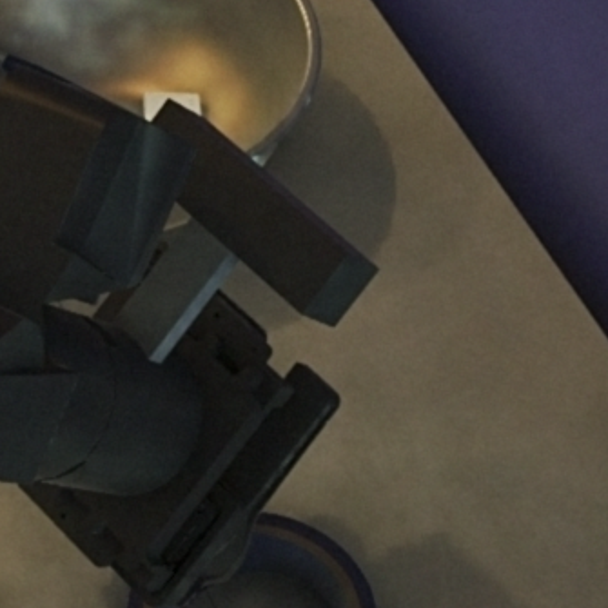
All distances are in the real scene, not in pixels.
Query: Next, the distance between the spot at pixel (561, 264) and the spot at pixel (412, 345). Reply in plain English.
Result: Around 114 mm, point to point.
Query: checking depth order, the spot at pixel (309, 309) or the spot at pixel (588, 140) nearer the camera? Reply in plain English.
Result: It looks like the spot at pixel (309, 309) is nearer.
Query: distance camera the spot at pixel (561, 264)
Reply in plain English.
Result: I'd estimate 901 mm.
Query: Which is at a greater distance from the camera, the spot at pixel (115, 354) or the spot at pixel (412, 345)? Reply in plain English.
Result: the spot at pixel (412, 345)
Query: Need depth of the spot at pixel (561, 374) from the camera. Reply in plain English.
Result: About 822 mm.
Query: What distance separates the spot at pixel (372, 418) from the camera? Reply in plain English.
Result: Roughly 801 mm.
Query: Estimate, in the real 3D scene, the distance from the spot at pixel (372, 418) to the spot at pixel (588, 140). Reply in plain English.
Result: About 165 mm, straight-line.
Query: Straight-line distance, the spot at pixel (309, 309) to the spot at pixel (115, 354)? Reply in plain English.
Result: It's about 64 mm.
